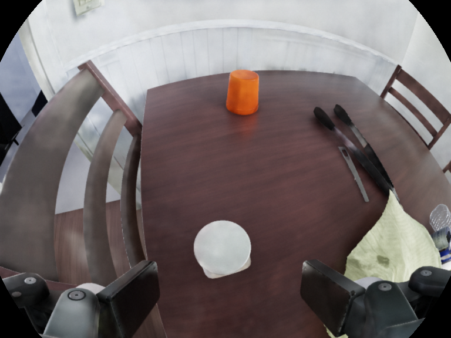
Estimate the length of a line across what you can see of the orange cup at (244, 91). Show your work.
True size ≈ 6.6 cm
Opposite edges: (227, 91), (258, 92)
Size in pixels = sqrt((258 - 227)^2 + (92 - 91)^2) = 31 px
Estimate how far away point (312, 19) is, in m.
0.39
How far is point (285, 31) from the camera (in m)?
0.42
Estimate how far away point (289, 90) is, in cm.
45.3
